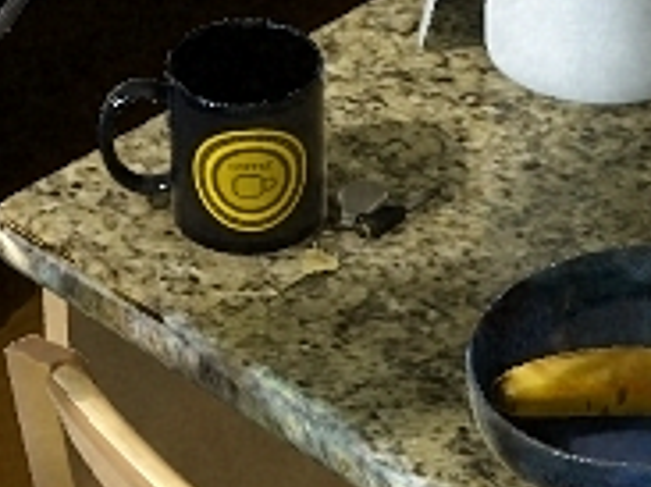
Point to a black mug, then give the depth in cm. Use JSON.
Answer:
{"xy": [225, 83], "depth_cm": 281.2}

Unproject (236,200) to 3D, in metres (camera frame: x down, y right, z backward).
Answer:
(-0.022, -0.047, -2.763)

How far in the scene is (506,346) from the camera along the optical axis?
2660 mm

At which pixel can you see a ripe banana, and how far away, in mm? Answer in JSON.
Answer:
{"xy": [528, 392], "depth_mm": 2621}

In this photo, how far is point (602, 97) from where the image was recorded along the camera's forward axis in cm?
288.7

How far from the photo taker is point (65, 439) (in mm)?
2632

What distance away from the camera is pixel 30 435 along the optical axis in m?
2.654

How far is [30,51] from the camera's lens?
15.311ft

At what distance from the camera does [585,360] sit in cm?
263.5

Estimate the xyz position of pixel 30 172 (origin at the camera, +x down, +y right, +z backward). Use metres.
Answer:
(-0.061, -0.254, -4.518)

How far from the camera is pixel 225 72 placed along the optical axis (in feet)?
9.212

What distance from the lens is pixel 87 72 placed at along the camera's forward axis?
4.639 m
